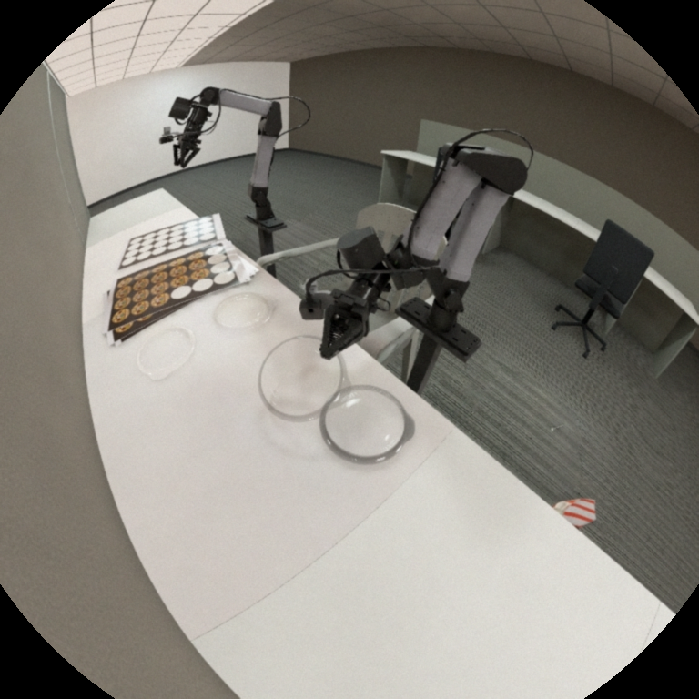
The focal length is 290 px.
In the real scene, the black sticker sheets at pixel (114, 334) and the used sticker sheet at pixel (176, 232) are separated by 623 millimeters, point to point.
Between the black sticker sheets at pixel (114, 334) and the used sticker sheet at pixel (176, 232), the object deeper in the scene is the used sticker sheet.
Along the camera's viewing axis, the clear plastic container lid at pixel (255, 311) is 658 millimeters out.
